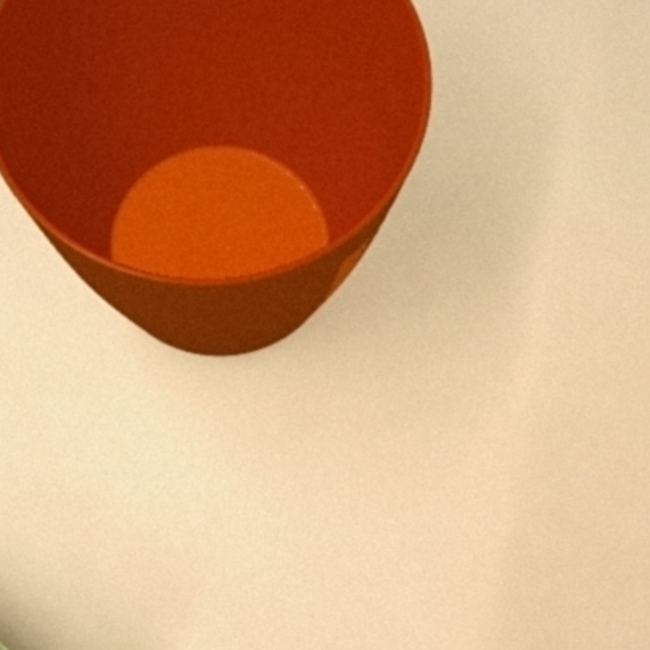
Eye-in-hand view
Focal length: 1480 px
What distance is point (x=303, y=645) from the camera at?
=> 30.1 centimetres
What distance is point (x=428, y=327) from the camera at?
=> 32.5 centimetres
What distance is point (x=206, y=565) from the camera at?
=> 30.5 centimetres
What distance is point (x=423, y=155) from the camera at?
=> 33.8 centimetres
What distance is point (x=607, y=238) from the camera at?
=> 33.3 centimetres
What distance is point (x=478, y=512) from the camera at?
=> 31.1 centimetres
